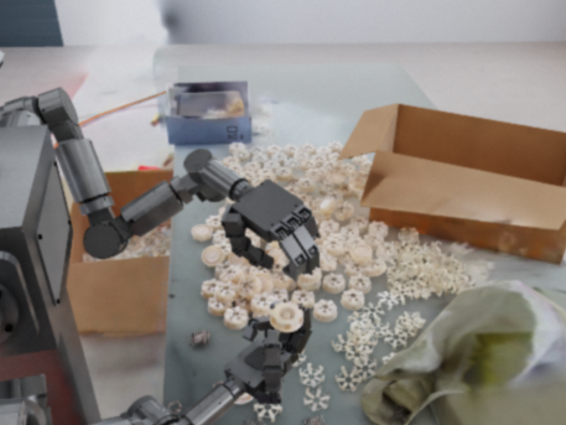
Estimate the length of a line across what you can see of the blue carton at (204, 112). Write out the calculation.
True size ≈ 37.1 cm
Edges: (165, 112), (251, 112)
Size in the image = 251 - 165 = 86 px
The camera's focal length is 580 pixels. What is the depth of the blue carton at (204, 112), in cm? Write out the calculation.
Distance from the camera = focal length * true size / size in the image = 580 * 37.1 / 86 = 250.2 cm
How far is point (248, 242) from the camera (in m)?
1.110
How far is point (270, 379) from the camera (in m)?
1.095
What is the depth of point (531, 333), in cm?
135.0
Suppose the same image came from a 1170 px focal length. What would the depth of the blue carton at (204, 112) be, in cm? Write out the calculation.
Distance from the camera = focal length * true size / size in the image = 1170 * 37.1 / 86 = 504.7 cm
